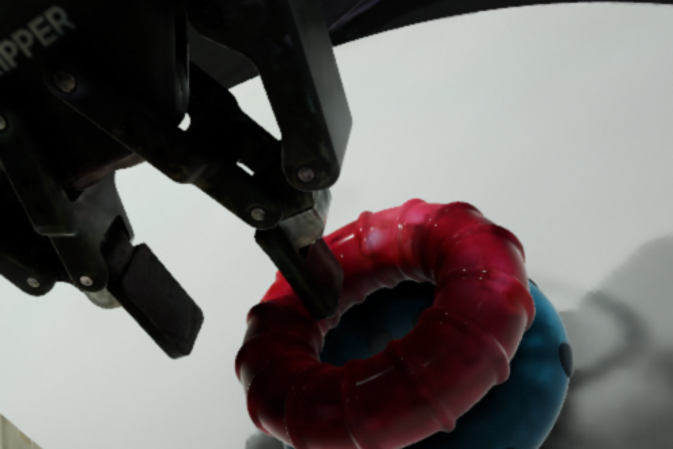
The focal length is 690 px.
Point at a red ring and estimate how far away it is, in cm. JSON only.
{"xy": [480, 335], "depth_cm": 17.2}
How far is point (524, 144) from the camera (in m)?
0.315
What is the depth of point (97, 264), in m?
0.212
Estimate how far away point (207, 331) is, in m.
0.345
